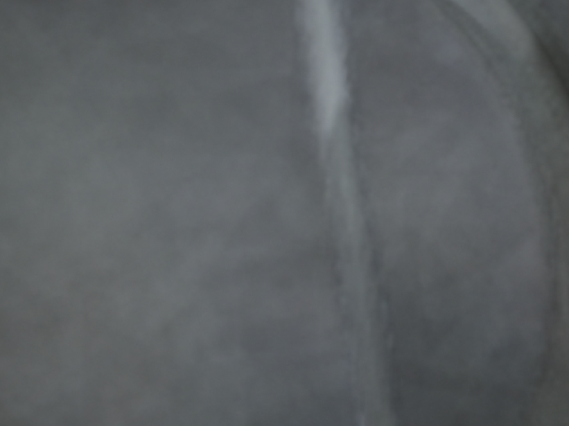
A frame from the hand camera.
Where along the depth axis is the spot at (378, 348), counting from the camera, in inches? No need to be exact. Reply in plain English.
From the viewpoint of this photo, the spot at (378, 348) is 3 inches away.
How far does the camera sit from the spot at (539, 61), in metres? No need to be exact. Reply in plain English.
Looking through the camera, the spot at (539, 61) is about 0.07 metres away.
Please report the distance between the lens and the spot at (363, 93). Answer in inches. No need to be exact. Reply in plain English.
In camera coordinates, the spot at (363, 93) has a depth of 3 inches.
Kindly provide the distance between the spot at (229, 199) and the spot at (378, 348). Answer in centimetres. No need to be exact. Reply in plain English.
The distance separating the spot at (229, 199) and the spot at (378, 348) is roughly 2 centimetres.
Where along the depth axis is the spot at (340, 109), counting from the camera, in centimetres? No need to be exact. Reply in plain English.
The estimated depth of the spot at (340, 109) from the camera is 7 centimetres.
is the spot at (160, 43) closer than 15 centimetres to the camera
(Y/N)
Y
